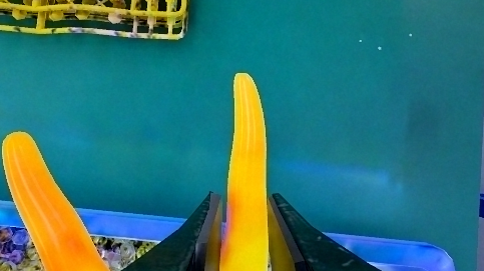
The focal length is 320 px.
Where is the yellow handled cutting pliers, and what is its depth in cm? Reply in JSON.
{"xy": [247, 252], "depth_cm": 11.3}
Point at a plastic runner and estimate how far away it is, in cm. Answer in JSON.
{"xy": [125, 34], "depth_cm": 21.5}
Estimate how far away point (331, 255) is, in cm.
6.9
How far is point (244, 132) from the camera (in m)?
0.121
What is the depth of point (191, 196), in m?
0.222
